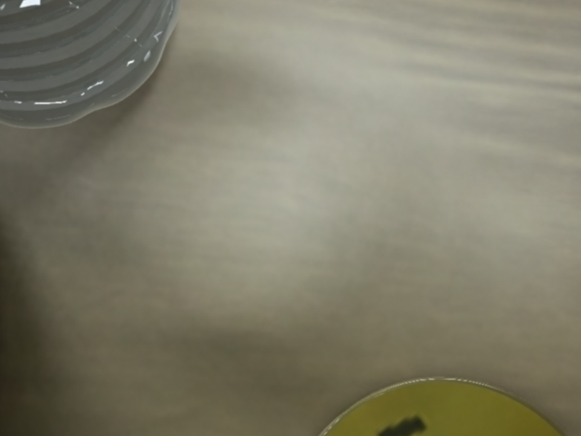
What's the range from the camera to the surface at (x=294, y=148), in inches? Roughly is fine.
8
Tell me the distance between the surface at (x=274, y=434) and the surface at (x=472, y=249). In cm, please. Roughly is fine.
6
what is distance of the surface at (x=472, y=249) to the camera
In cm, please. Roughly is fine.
19
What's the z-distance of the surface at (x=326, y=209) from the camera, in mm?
194
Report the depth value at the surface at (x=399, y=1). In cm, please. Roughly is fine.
21
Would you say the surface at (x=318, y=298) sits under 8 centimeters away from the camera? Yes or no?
No.
